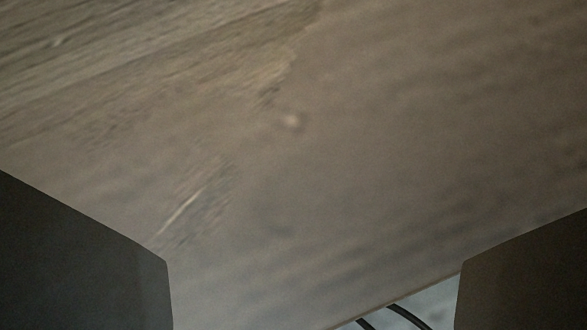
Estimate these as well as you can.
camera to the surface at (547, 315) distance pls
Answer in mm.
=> 61
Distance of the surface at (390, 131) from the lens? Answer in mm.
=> 219
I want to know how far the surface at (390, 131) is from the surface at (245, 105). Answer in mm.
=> 47
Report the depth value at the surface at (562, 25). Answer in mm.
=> 228
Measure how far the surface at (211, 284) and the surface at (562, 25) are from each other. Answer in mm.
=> 142
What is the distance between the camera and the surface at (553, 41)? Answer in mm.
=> 226
